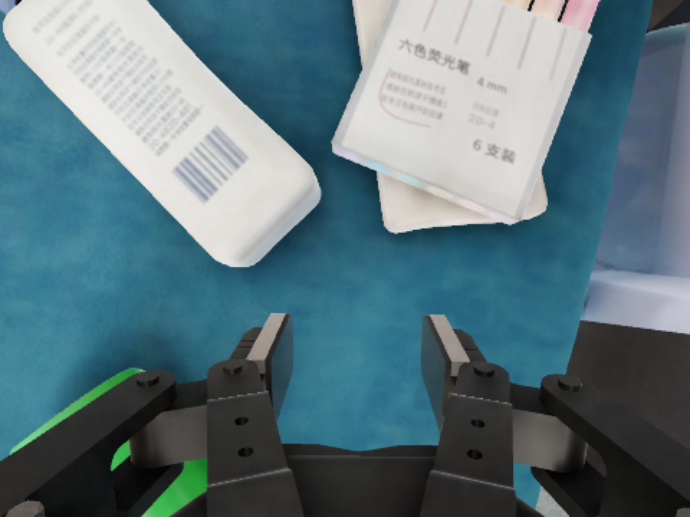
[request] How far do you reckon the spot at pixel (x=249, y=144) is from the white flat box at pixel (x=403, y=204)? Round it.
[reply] 3 inches.
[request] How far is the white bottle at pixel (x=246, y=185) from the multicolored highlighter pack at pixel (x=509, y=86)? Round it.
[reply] 5 inches.
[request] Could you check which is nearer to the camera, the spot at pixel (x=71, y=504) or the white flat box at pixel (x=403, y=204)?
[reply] The spot at pixel (x=71, y=504).
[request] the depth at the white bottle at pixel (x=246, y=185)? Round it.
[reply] 8 inches.
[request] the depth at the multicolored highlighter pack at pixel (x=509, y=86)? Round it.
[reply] 8 inches.
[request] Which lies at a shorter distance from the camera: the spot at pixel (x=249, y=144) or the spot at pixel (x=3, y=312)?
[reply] The spot at pixel (x=249, y=144).
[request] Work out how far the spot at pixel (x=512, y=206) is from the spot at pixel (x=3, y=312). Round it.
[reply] 10 inches.
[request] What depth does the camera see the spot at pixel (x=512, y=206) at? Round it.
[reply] 8 inches.
